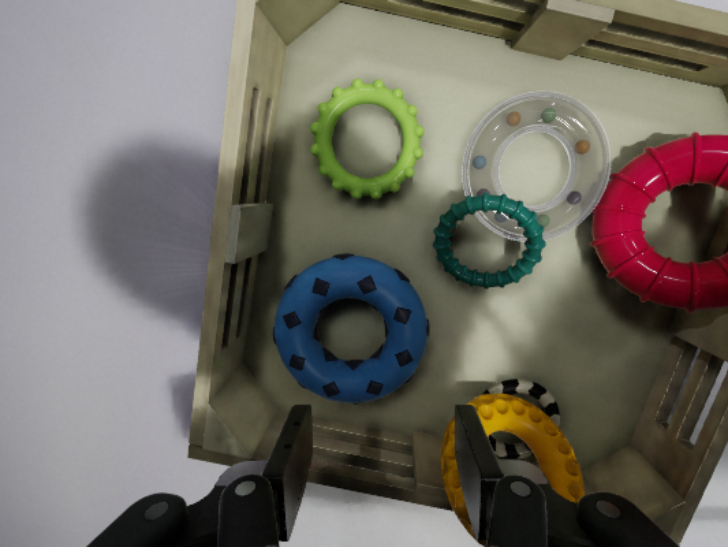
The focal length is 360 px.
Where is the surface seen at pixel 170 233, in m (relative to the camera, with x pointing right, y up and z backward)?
(-0.127, 0.027, -0.248)

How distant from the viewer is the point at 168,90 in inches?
9.01

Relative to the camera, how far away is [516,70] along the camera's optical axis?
205mm

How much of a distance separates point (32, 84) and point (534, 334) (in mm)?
354

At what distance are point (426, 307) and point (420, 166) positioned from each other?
0.296 feet

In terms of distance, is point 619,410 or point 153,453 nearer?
point 619,410

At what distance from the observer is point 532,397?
0.25 m

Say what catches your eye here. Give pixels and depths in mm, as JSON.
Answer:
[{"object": "lime green ring", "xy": [392, 103], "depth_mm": 204}, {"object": "clear ring", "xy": [514, 115], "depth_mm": 190}, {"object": "blue ring", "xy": [314, 291], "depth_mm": 213}]

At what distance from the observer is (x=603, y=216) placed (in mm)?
199

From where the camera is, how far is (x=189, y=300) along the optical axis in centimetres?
25.7

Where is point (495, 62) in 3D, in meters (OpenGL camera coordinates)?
(0.076, 0.122, -0.205)

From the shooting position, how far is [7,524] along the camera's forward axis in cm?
31.1

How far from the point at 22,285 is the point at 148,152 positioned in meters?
0.13

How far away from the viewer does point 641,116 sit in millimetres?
204

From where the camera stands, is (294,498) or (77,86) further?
(77,86)

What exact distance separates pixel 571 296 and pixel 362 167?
0.16 meters

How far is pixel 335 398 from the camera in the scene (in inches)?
9.04
